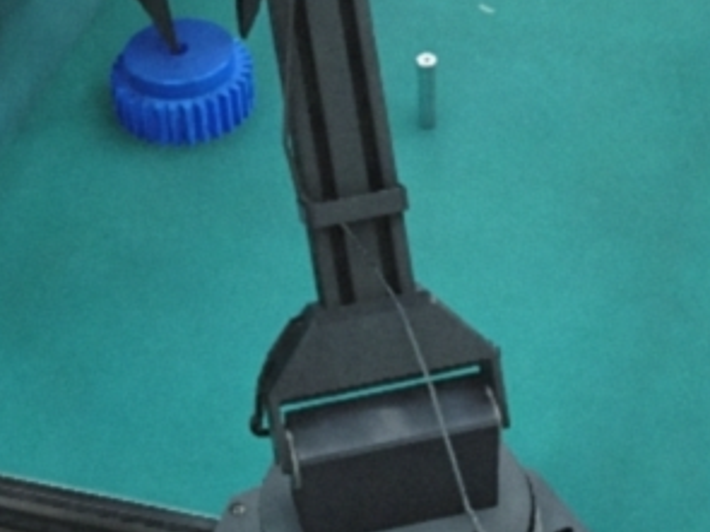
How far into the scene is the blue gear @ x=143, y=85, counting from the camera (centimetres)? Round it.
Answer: 119 centimetres
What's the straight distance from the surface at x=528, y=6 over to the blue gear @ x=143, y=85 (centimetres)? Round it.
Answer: 30 centimetres
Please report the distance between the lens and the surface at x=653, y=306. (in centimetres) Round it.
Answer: 107 centimetres
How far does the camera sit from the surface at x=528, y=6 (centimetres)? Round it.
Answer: 131 centimetres
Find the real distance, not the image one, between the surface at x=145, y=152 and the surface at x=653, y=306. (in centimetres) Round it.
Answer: 36 centimetres
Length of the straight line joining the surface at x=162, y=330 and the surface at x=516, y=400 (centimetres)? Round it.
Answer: 22 centimetres
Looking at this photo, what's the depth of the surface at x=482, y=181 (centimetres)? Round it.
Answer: 116 centimetres
